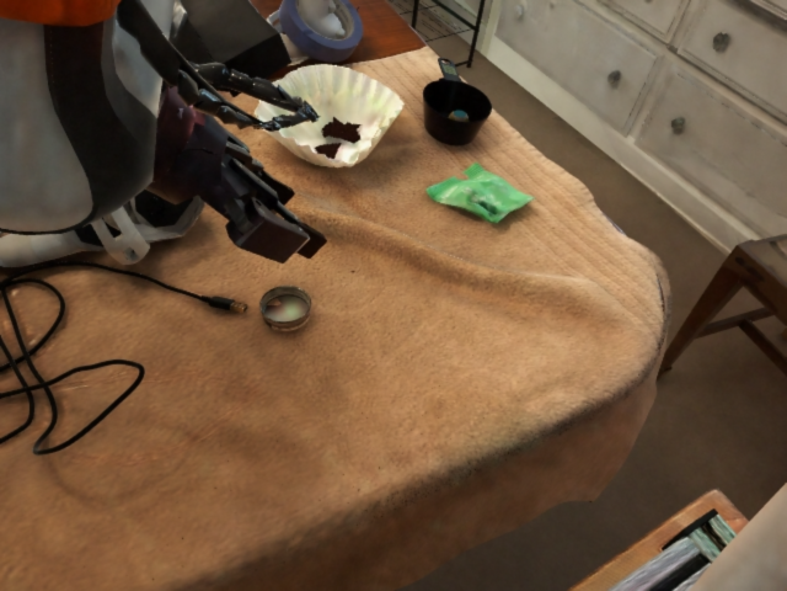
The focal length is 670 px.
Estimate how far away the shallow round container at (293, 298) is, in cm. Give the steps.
True span ≈ 4.5 cm
Opposite edges: (259, 308), (311, 308)
Apparent span = 311 - 259 = 52 px
Distance = focal length · true span / apparent span = 670 · 4.5 / 52 = 58.0 cm
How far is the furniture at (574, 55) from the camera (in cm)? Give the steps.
True span ≈ 26.6 cm
Opposite edges: (555, 82), (603, 16)
Apparent span = √((603 - 555)² + (82 - 16)²) = 82 px
Distance = focal length · true span / apparent span = 670 · 26.6 / 82 = 217.3 cm
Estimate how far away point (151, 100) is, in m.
0.259
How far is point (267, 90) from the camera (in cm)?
33.5
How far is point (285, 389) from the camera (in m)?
0.545
